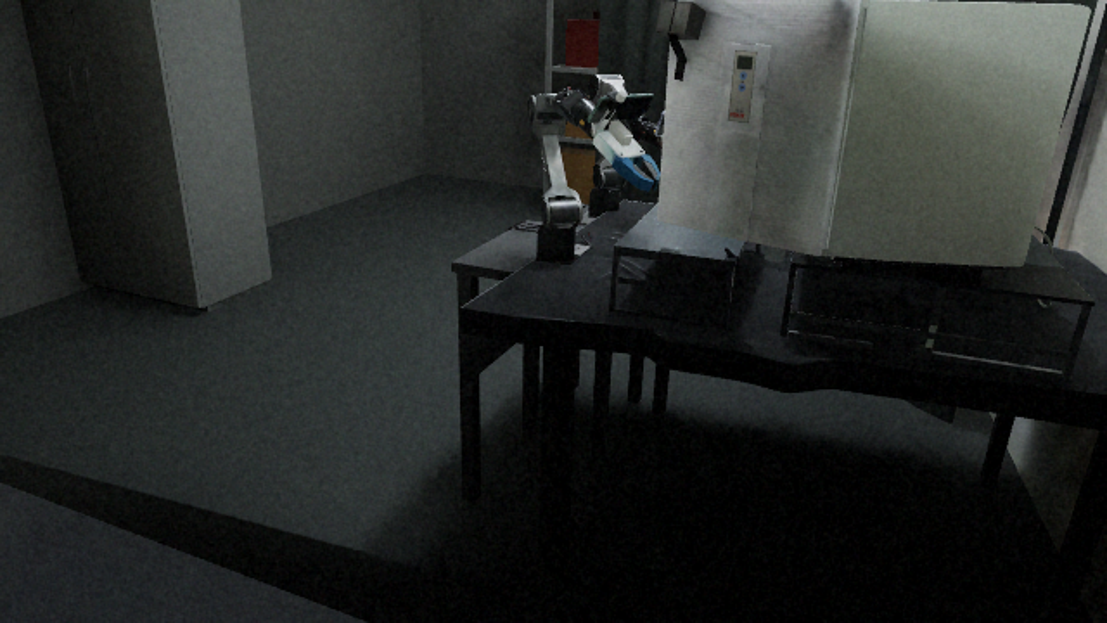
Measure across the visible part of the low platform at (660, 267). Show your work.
Real size ≈ 25.6 cm
Edge pixels: (614, 248), (731, 296)
Size in the image = √((731 - 614)² + (296 - 248)²) = 126 px
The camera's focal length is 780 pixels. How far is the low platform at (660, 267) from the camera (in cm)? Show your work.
Depth = focal length · real size / size in the image = 780 · 25.6 / 126 = 158.5 cm
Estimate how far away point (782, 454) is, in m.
2.517
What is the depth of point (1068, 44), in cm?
123.8
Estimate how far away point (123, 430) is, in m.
2.554
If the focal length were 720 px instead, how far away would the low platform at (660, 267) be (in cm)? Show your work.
Depth = focal length · real size / size in the image = 720 · 25.6 / 126 = 146.3 cm
